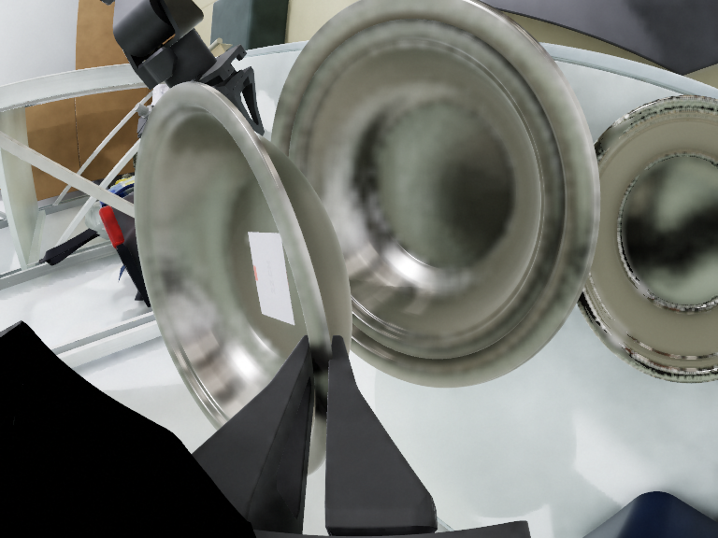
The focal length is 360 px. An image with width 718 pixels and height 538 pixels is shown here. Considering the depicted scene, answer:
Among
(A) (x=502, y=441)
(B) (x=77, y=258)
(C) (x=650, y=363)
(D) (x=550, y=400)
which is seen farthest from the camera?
(B) (x=77, y=258)

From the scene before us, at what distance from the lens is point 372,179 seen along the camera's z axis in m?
0.295

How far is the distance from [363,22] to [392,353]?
0.222m

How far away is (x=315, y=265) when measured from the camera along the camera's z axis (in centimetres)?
12.2

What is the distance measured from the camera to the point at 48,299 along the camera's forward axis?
0.675 m

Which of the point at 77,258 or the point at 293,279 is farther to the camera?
the point at 77,258

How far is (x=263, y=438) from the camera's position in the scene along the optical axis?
7.0 cm

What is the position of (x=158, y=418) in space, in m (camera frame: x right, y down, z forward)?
(-0.321, 0.240, 0.477)

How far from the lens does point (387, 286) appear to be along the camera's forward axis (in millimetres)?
286

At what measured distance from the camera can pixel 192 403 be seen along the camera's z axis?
1.705ft

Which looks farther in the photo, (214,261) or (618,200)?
(214,261)

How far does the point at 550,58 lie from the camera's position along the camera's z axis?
4.58 inches

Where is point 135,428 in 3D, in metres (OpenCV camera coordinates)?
(-0.011, 0.008, 0.014)

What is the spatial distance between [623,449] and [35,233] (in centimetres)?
151.5

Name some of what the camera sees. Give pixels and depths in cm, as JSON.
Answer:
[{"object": "steel bowl", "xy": [365, 14], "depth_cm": 17.4}]

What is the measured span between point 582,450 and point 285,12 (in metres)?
1.300

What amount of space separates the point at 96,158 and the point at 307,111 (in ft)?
4.980

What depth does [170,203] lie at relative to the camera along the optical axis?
229 mm
